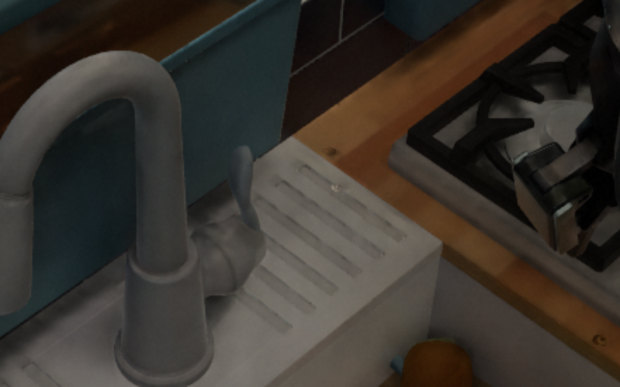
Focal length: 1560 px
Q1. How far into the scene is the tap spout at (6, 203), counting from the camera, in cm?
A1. 62.4cm

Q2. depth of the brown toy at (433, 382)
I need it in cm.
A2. 87.0cm

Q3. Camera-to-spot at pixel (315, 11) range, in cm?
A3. 85.7cm

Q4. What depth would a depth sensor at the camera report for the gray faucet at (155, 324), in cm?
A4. 75.4cm

